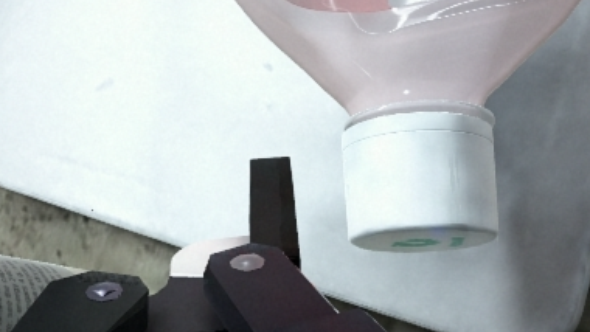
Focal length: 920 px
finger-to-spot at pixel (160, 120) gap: 0.140 meters
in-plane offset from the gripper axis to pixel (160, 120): left by 0.065 meters, down by 0.028 meters
